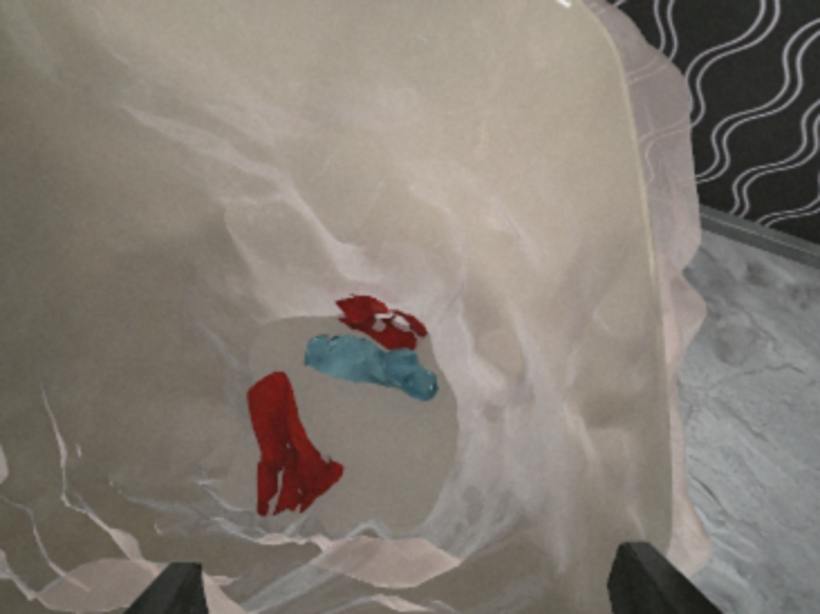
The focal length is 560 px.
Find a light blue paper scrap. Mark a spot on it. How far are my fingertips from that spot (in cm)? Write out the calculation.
Where the fingertips would meet: at (411, 581), depth ≈ 9.5 cm
Light blue paper scrap: at (355, 361), depth ≈ 36.0 cm
Forward = object depth - fingertip depth = 36.0 - 9.5 = 26.5 cm
Right of the fingertips ≈ -4.5 cm
Down from the fingertips ≈ -1.9 cm
Distance = sqrt(forward^2 + right^2 + down^2) = sqrt(26.5^2 + (-4.5)^2 + (-1.9)^2) = 26.9 cm
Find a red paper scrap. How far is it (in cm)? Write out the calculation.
Pixel: (355, 317)
Edges: (336, 302), (416, 340)
Span in pixels = sqrt((416 - 336)^2 + (340 - 302)^2) = 89 px
Actual span ≈ 6.2 cm
Distance from the camera = focal length * actual span / span in pixels = 560 * 6.2 / 89 = 39.0 cm
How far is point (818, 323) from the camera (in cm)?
42.9
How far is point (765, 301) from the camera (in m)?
0.433
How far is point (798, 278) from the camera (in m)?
0.440
